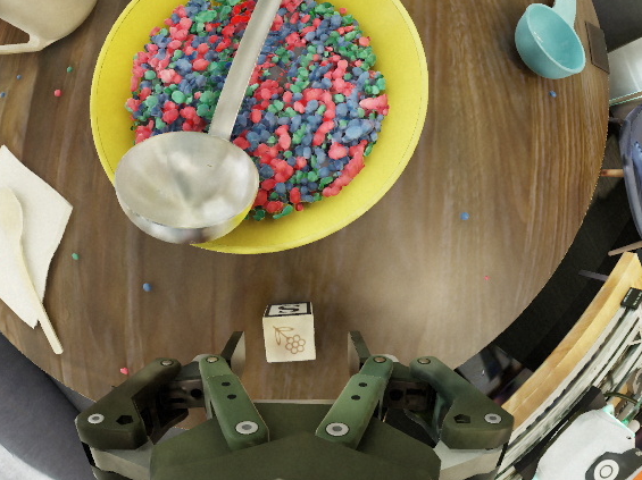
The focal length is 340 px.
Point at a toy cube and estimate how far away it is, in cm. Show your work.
Location: (284, 331)
Edges: (263, 333), (313, 330)
Span in the image = sqrt((313 - 263)^2 + (333 - 330)^2) = 50 px
True span: about 2.9 cm
Distance from the camera = focal length * true span / span in the image = 340 * 2.9 / 50 = 19.7 cm
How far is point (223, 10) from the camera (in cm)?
17.4
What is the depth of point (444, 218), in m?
0.22
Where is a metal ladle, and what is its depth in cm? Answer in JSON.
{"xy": [158, 188], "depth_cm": 16.3}
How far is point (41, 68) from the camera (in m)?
0.21
